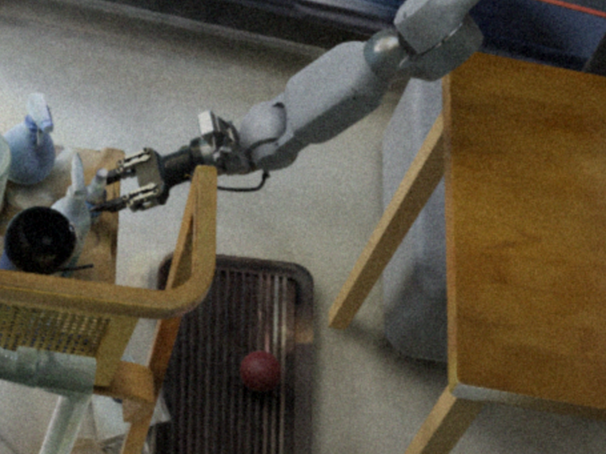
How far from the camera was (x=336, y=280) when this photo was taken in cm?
390.6

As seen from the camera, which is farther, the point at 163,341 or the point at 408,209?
the point at 408,209

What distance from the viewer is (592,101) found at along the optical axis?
3.29m

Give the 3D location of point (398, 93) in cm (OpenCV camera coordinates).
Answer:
(18.4, -25.5, 414.3)

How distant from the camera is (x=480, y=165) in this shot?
316.0 cm

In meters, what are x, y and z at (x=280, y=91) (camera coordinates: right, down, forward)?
(-0.043, -0.258, 4.112)

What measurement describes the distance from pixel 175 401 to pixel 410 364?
453 millimetres

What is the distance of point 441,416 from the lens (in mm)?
3086

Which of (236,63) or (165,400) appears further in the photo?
(236,63)

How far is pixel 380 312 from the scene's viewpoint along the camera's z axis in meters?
3.89

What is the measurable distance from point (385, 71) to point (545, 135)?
0.28m

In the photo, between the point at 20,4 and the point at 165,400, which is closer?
the point at 165,400

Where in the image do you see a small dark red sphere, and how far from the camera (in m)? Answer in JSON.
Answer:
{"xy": [261, 378], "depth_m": 3.667}

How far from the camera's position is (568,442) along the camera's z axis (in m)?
3.84

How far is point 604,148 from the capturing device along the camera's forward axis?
3244mm

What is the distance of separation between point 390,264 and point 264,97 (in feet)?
1.54

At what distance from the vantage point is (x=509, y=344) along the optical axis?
3000mm

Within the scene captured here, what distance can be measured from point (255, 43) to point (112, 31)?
10.51 inches
